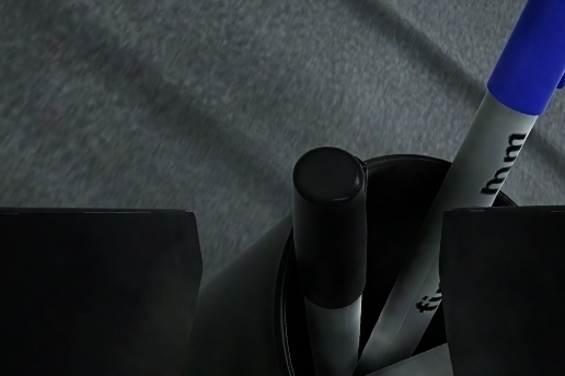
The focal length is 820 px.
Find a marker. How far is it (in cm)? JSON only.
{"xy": [319, 234], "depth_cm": 13.4}
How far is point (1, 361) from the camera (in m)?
0.06
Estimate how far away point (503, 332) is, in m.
0.08
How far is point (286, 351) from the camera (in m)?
0.15
